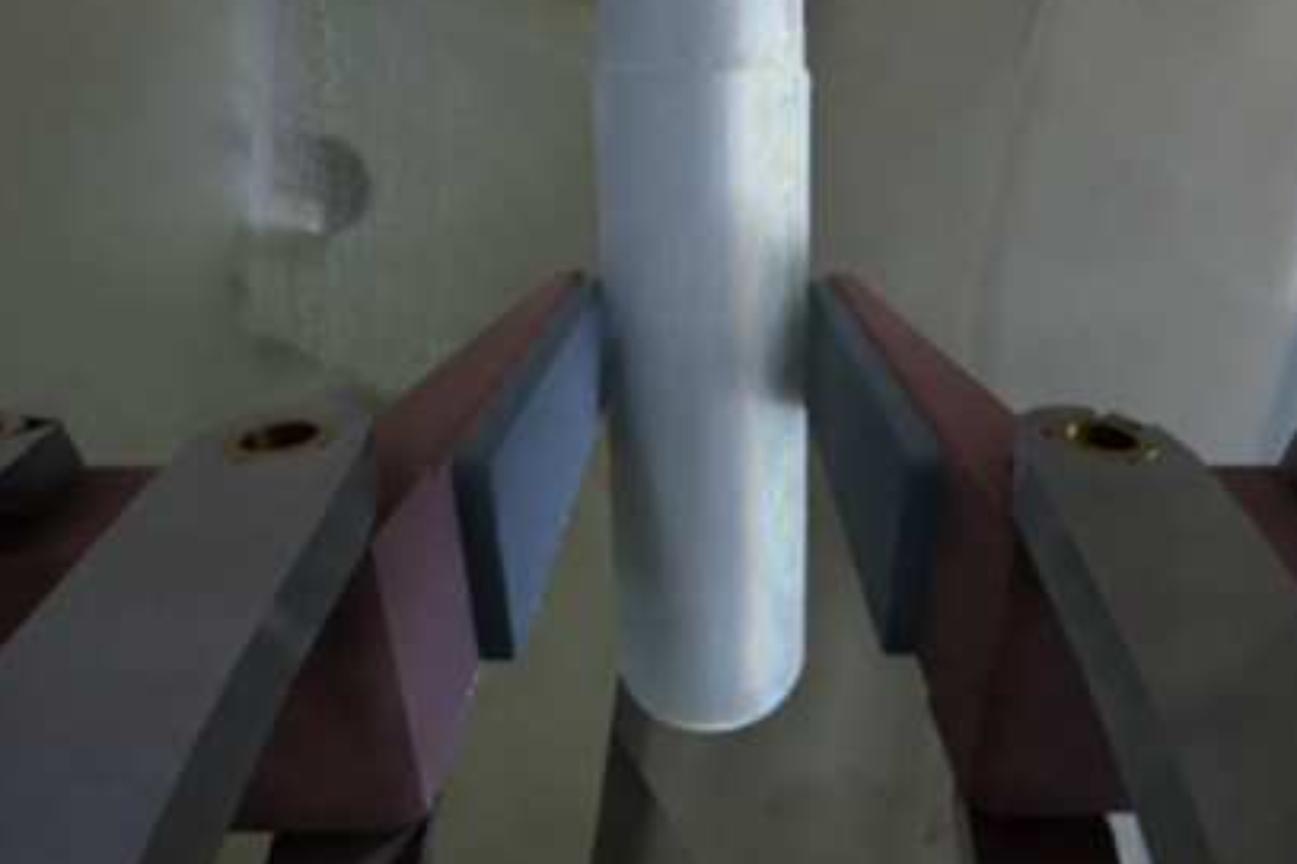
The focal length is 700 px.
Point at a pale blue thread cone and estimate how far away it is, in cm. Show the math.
Position in the image: (683, 463)
Opposite edges: (606, 337), (806, 337)
Size in the image = 806 - 606 = 200 px
Actual size: about 3.0 cm
Distance from the camera = focal length * actual size / size in the image = 700 * 3.0 / 200 = 10.5 cm
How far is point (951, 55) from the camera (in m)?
0.187
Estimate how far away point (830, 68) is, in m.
0.234
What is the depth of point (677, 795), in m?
0.270
